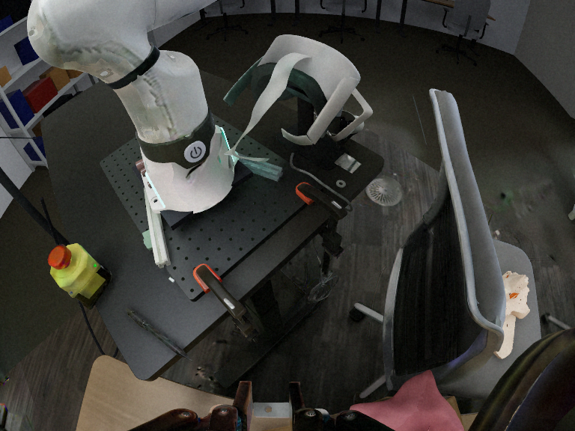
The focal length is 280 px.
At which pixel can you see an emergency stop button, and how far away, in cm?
(64,261), 33.9 cm

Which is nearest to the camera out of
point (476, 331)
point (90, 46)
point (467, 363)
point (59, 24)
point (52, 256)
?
point (59, 24)

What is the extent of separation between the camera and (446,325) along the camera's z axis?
502mm

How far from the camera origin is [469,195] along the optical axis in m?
0.261

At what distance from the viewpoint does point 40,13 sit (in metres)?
0.135

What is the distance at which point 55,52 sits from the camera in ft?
0.559

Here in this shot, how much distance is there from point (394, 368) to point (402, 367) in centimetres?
2.6

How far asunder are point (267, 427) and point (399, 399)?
12.36 inches

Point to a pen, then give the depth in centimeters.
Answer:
[145, 326], 36.5 centimeters

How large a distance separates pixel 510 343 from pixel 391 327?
35.2 cm

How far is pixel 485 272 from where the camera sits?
21.1 cm

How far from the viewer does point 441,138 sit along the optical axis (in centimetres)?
32.2

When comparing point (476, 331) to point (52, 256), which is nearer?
point (476, 331)

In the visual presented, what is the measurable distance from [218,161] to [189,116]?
0.108m

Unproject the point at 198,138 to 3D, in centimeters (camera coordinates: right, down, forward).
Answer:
(-12.2, -10.5, 36.2)

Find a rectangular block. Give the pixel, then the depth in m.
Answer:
(281, 408), 0.146 m

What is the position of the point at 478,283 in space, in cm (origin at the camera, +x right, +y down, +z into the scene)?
(17.1, 6.2, 21.0)

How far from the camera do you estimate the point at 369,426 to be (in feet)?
0.306

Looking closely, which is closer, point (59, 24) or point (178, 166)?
point (59, 24)

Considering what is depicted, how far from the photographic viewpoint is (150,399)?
43.1 centimetres
